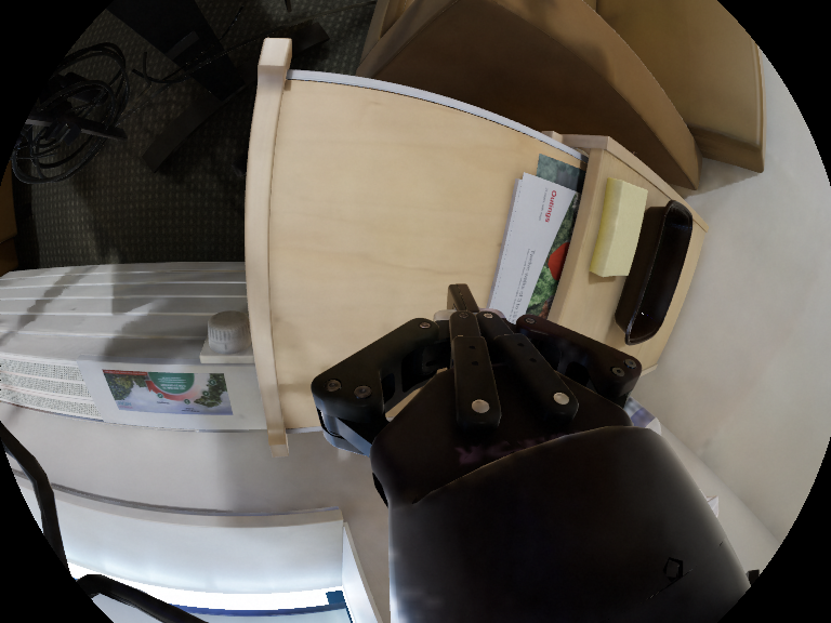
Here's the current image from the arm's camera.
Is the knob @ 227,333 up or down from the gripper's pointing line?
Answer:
Down.
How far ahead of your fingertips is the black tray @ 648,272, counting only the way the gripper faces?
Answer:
About 0.115 m.
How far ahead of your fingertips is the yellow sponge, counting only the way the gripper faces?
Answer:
About 0.108 m.
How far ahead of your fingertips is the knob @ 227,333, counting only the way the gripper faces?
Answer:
About 0.127 m.
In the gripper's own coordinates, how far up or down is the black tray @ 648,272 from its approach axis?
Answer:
Down by 0.021 m.
